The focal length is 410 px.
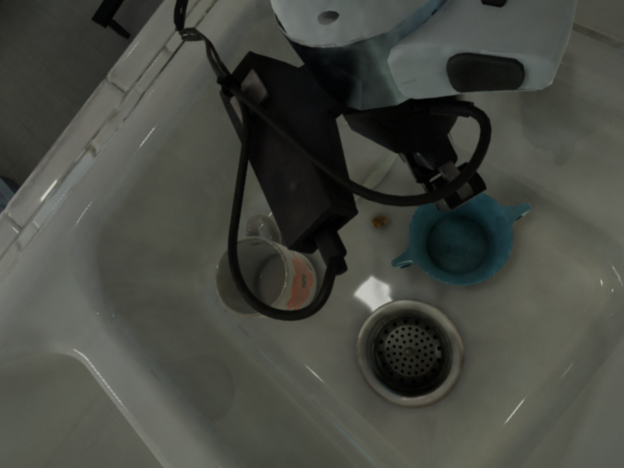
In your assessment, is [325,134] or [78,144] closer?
[325,134]

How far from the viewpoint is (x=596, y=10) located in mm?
258

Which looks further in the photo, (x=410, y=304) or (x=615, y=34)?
(x=410, y=304)

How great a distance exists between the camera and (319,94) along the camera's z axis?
0.23 m

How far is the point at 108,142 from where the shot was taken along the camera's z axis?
1.192ft

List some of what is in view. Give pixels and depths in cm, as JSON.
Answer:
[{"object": "blue cup", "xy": [446, 239], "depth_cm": 44.3}, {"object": "utensil", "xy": [379, 175], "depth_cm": 49.3}]

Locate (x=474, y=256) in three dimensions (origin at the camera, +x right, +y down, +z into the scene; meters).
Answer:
(0.174, 0.024, 0.432)

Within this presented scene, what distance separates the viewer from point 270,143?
22.9 centimetres

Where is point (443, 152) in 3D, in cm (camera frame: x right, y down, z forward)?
(8.4, -5.3, 25.8)

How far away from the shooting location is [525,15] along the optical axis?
16.2 cm

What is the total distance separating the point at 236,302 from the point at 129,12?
175.2cm

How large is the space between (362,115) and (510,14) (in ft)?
0.29

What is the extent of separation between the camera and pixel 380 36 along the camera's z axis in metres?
0.17

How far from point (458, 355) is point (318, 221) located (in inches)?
12.34

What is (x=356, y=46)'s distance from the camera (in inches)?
6.63

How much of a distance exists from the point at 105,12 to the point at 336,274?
185.1cm

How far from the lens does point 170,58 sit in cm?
36.0

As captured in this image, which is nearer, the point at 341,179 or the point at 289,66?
the point at 341,179
